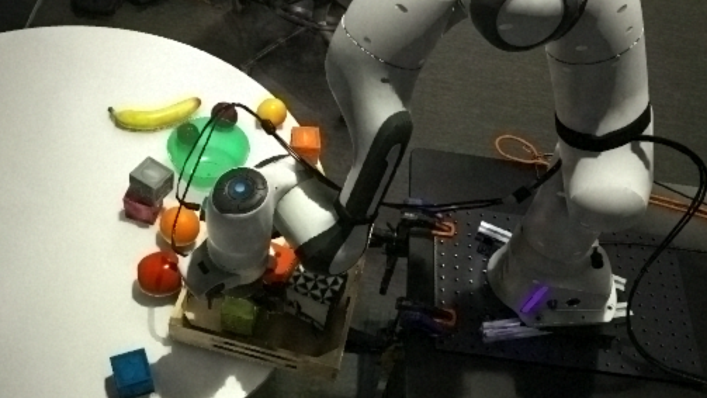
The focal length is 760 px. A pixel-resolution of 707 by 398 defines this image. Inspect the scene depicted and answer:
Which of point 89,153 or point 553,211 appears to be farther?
point 89,153

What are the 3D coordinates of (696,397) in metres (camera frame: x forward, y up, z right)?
(1.284, -0.332, 0.569)

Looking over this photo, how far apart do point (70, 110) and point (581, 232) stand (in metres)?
1.00

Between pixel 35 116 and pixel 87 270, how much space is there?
0.39m

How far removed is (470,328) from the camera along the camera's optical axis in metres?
1.28

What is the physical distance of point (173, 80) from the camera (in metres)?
1.60

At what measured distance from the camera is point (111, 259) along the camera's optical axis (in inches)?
51.39

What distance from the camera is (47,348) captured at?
118.4 centimetres

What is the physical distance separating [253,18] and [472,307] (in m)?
1.92

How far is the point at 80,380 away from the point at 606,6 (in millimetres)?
912

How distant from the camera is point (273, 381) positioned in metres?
2.00

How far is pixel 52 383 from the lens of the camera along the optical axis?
114.9cm

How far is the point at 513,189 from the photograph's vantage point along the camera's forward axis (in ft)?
4.95

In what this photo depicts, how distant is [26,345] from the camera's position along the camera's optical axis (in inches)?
46.49

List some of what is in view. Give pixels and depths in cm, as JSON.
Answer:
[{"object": "yellow banana", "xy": [132, 121], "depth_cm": 147.5}, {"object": "blue block", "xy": [134, 386], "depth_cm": 113.0}, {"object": "grey block", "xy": [148, 186], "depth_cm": 129.2}]

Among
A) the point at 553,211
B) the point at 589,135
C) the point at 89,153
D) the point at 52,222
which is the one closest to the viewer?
the point at 589,135

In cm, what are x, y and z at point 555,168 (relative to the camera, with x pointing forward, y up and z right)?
(102.6, 3.9, 26.6)

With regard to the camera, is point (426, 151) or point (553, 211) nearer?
point (553, 211)
